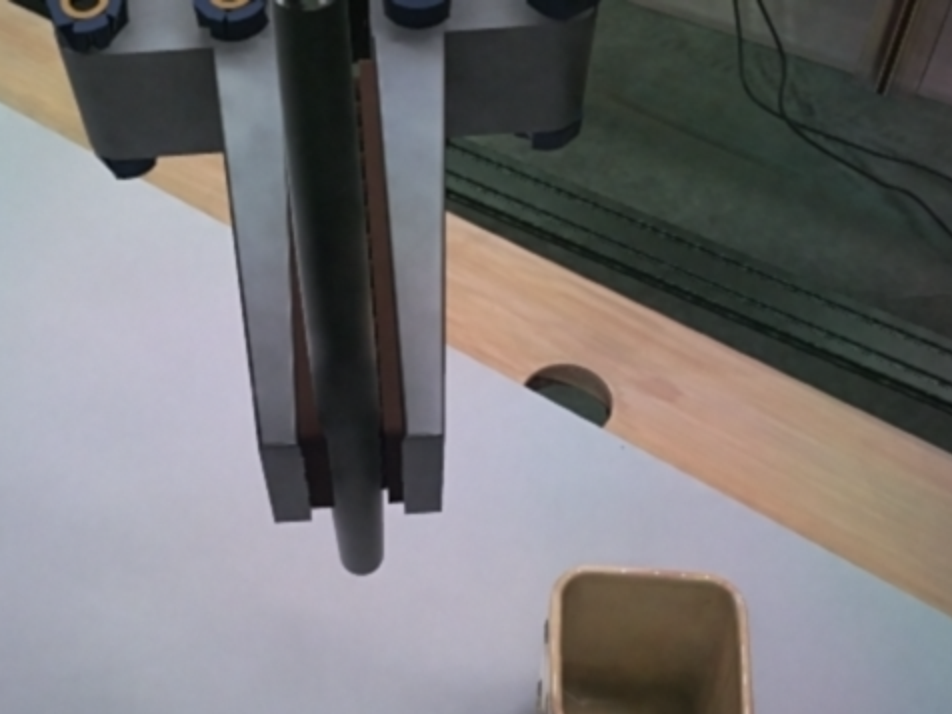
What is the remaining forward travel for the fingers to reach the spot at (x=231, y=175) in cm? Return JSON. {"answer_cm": 7.5}
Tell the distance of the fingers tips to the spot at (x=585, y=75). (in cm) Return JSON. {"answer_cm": 10.7}
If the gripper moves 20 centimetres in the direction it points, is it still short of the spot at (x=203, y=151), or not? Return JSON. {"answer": false}
